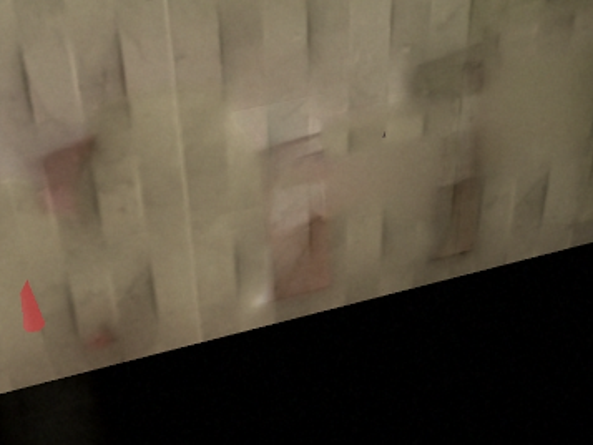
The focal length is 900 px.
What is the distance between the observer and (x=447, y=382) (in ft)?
3.109

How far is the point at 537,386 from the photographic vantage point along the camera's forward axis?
100.5 cm

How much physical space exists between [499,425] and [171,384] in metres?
0.403

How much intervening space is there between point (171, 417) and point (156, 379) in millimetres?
52

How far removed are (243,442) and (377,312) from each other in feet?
0.608

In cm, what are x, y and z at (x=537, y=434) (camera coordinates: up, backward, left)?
(-24.2, -105.1, -27.2)

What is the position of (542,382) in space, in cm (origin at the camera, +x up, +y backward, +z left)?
(-17.5, -100.5, -26.5)

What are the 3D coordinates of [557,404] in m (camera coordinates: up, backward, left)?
(-0.204, -1.035, -0.289)

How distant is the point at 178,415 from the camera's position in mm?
832

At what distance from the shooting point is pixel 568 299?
0.949 m

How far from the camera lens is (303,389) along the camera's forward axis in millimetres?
875

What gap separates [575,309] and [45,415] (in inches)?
21.54

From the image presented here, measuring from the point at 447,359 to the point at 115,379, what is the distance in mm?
345

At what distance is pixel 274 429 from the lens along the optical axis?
0.889 metres

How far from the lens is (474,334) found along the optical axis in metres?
0.924

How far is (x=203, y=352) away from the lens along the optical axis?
804 millimetres

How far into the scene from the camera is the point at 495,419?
100.9 cm

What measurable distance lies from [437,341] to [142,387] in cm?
30.1

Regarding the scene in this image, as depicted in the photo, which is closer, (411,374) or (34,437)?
(34,437)
